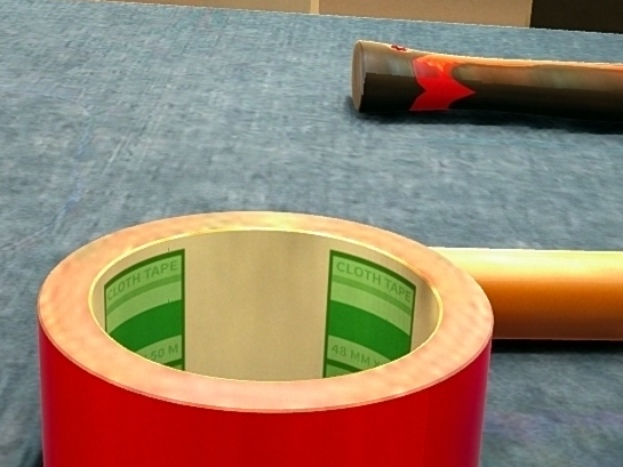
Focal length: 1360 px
Prompt: Determine whether the point at x=434, y=119 is positioned at a distance of less than 30in from the camera.
Response: Yep.

Prompt: Please report the distance between the lens and the point at x=391, y=376.
Response: As far as I can tell, the point at x=391, y=376 is 10.8in from the camera.

Prompt: is the point at x=226, y=85 closer than 44in to the camera
Response: Yep.

Prompt: camera distance: the point at x=96, y=182 less than the point at x=164, y=317?
Response: Nope.

Prompt: hey which is further back, the point at x=197, y=163 or the point at x=94, y=379
Response: Comparing the point at x=197, y=163 with the point at x=94, y=379, the object at greater depth is the point at x=197, y=163.

Prompt: How far does the point at x=197, y=163 sit from the point at x=96, y=182?
Response: Straight-line distance, the point at x=96, y=182 to the point at x=197, y=163: 1.6in.

